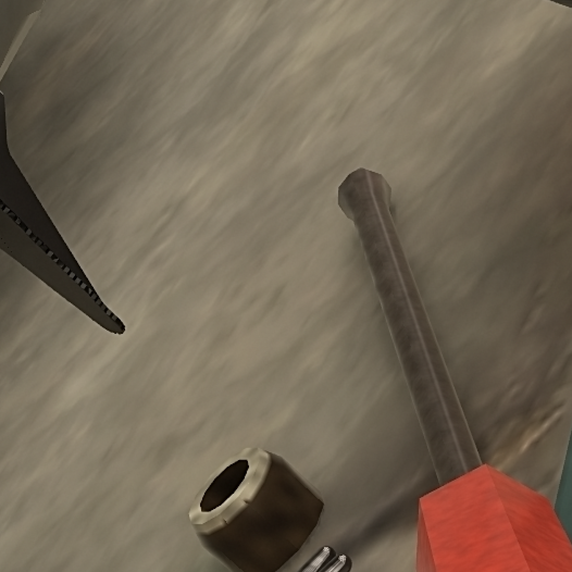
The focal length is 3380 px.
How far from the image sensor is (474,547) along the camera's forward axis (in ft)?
1.39

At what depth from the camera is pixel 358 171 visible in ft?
1.98

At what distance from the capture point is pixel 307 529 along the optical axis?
53.1cm

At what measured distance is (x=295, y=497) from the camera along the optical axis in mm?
531

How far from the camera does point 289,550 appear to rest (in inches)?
20.86

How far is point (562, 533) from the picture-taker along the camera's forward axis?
1.434ft

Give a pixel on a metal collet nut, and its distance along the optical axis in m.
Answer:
[238, 508], 0.527 m

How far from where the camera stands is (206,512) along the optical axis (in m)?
0.53
